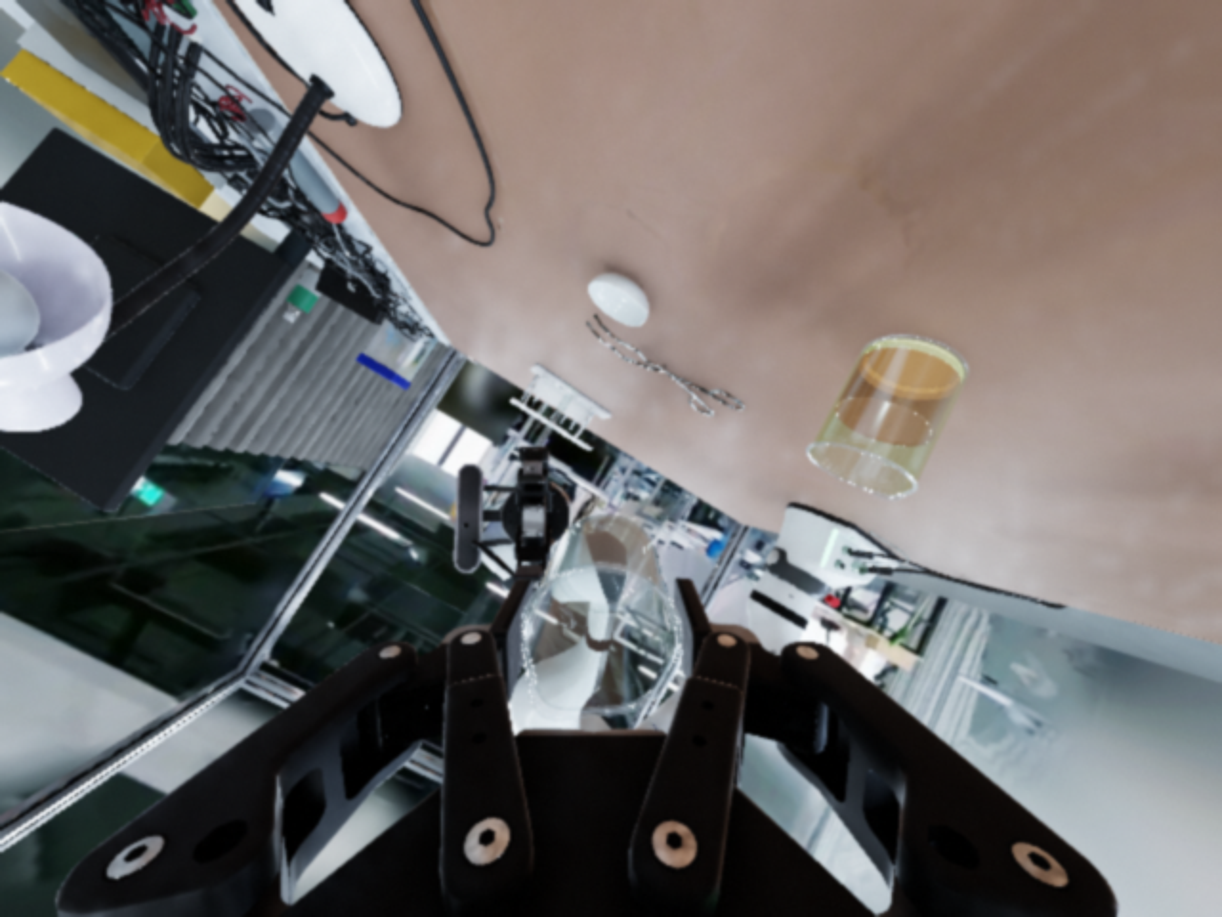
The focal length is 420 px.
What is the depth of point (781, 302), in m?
0.328
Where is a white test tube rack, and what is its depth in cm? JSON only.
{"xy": [552, 388], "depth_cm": 98.4}
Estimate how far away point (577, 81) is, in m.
0.248
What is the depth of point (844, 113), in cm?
19.0
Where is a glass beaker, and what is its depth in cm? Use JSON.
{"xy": [902, 438], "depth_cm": 26.5}
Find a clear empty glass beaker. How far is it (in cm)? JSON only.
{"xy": [615, 610], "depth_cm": 20.1}
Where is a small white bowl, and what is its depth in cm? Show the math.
Pixel: (623, 306)
Edges: (592, 279), (647, 316)
Size in pixels = √((647 − 592)² + (316 − 279)²) = 66 px
True size ≈ 6.9 cm
Distance = focal length × true size / size in pixels = 420 × 6.9 / 66 = 43.9 cm
